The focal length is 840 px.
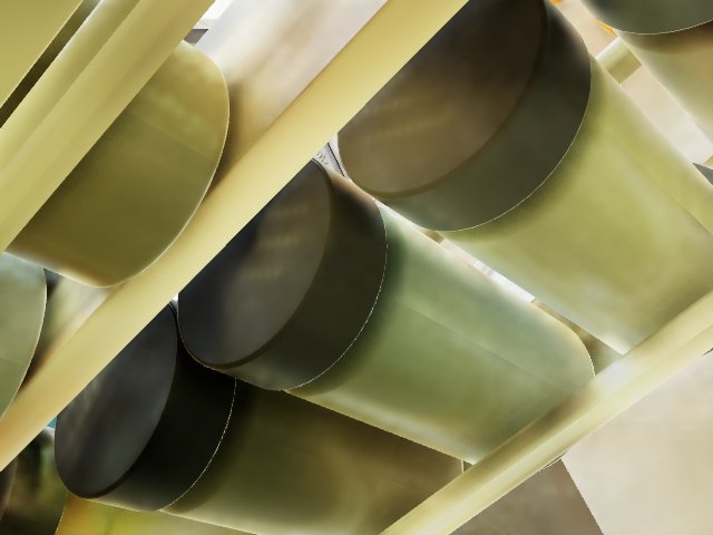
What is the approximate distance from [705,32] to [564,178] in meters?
0.034

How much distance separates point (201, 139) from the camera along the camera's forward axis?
0.443 feet

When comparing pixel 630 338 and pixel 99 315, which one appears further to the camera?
pixel 630 338

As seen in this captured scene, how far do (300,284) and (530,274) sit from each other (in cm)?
4.9

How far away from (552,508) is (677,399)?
1.922 ft

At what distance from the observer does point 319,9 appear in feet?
0.457

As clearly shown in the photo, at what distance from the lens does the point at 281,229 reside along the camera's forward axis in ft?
0.561

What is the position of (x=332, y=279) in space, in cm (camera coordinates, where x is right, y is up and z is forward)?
(-0.5, -0.2, 15.9)

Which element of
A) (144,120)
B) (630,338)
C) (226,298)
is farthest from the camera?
(630,338)

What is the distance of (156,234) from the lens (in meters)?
0.135

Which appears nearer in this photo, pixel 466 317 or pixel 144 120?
pixel 144 120

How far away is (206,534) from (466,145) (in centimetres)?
13.8

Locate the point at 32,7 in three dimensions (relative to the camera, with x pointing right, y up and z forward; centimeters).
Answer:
(-3.1, 2.5, 8.0)

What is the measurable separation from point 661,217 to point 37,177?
0.122m

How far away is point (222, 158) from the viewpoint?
143 millimetres

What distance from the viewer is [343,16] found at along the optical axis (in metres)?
0.133

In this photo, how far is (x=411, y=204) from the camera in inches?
6.01

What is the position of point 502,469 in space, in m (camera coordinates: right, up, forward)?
(0.034, -0.047, 0.196)

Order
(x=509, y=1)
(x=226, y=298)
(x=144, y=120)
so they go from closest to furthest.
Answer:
(x=144, y=120) → (x=509, y=1) → (x=226, y=298)

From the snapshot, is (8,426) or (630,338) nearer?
(8,426)

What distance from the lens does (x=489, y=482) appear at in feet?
0.647

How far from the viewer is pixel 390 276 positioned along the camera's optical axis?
17.4 centimetres
